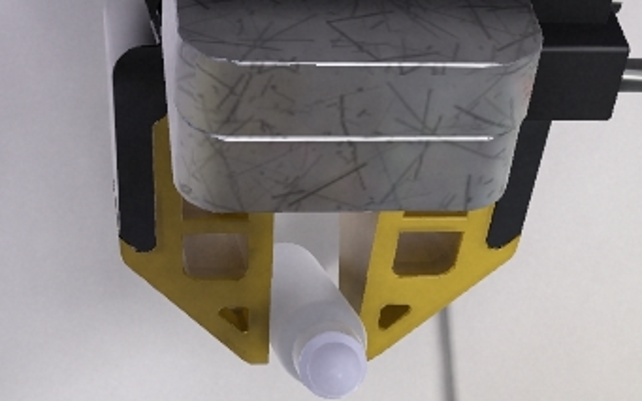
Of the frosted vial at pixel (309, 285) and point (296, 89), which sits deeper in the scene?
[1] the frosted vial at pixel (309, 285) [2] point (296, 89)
1
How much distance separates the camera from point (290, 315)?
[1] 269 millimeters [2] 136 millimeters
1
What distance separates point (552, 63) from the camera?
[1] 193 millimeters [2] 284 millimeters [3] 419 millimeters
1
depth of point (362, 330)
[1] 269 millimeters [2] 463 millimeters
1
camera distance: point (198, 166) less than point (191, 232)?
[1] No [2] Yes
2
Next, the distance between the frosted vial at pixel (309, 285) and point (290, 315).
13 millimeters.
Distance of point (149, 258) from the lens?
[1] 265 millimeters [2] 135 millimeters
1
